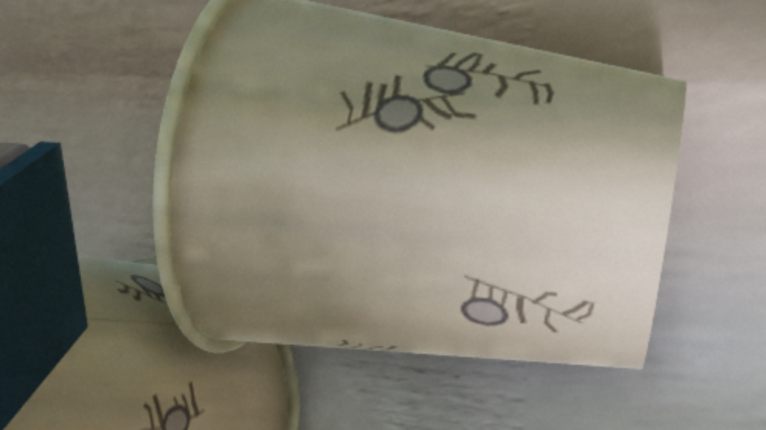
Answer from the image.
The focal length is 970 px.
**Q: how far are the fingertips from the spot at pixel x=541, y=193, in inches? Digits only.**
2.3

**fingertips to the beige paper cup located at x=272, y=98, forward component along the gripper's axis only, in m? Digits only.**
0.065

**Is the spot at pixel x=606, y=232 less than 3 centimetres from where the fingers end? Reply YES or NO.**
NO

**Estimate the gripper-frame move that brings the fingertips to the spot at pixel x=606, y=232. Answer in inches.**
0.8 to the right, then 0.7 down, then 2.1 forward

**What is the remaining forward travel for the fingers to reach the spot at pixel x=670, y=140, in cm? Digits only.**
6.1

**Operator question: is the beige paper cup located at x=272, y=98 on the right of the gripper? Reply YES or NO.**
NO

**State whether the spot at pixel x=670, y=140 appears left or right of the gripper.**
right

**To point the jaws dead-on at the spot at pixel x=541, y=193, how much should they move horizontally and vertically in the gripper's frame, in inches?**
0.4 to the right, then 0.5 down

